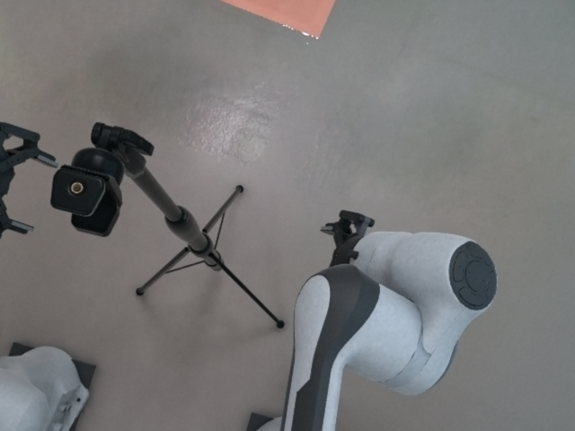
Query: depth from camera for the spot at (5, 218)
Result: about 847 mm
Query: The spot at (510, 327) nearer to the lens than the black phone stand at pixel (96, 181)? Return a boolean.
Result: false
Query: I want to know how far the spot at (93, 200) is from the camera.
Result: about 460 mm
